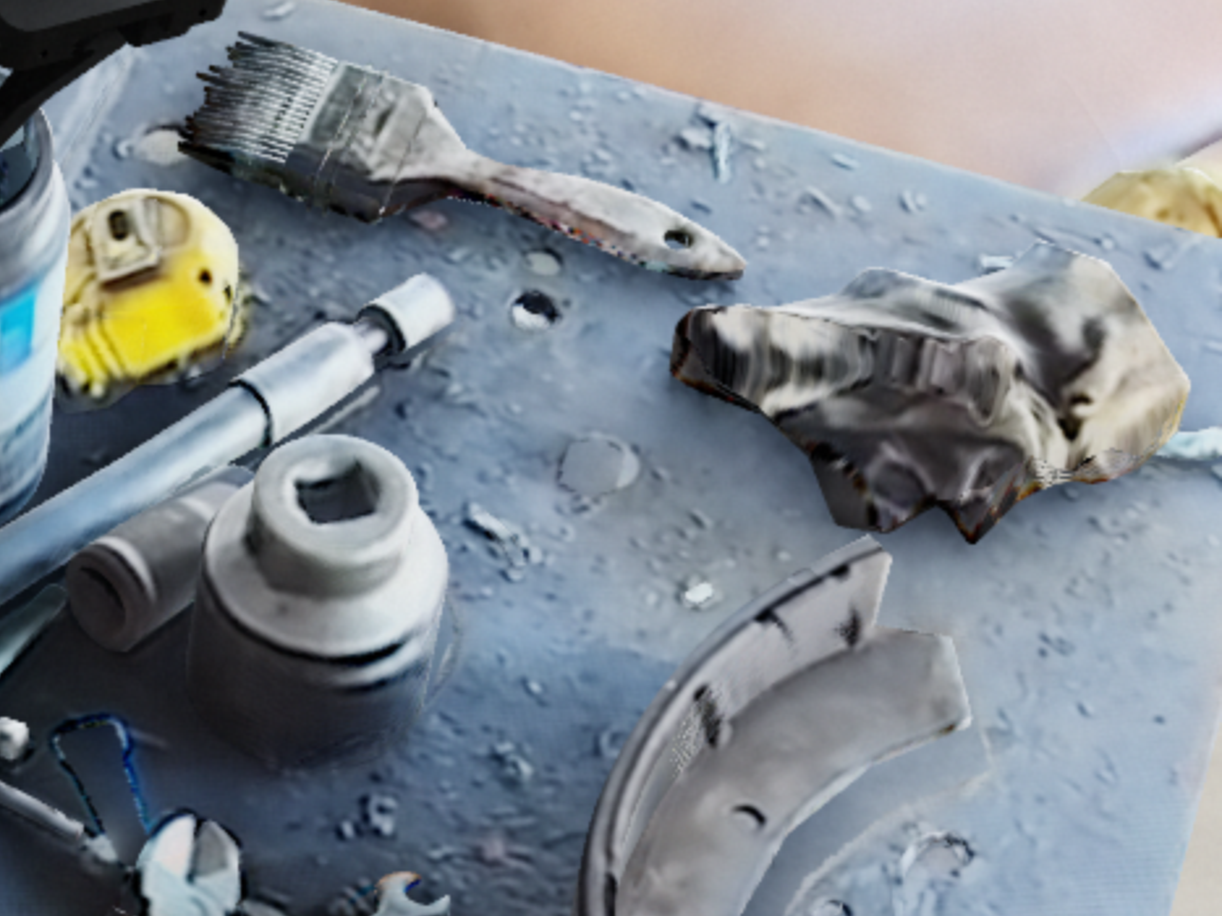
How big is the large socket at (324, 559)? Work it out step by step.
Actual size ≈ 9.0 cm
Edges: (295, 766), (343, 434)
Apparent size = √((343 - 295)² + (766 - 434)²) = 335 px
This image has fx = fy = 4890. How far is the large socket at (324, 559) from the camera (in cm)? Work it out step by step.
Depth = focal length · actual size / apparent size = 4890 · 9.0 / 335 = 131.4 cm
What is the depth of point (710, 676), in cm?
123.7
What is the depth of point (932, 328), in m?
1.382
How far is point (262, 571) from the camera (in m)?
1.265
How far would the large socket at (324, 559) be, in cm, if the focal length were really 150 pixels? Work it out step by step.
Depth = focal length · actual size / apparent size = 150 · 9.0 / 335 = 4.0 cm
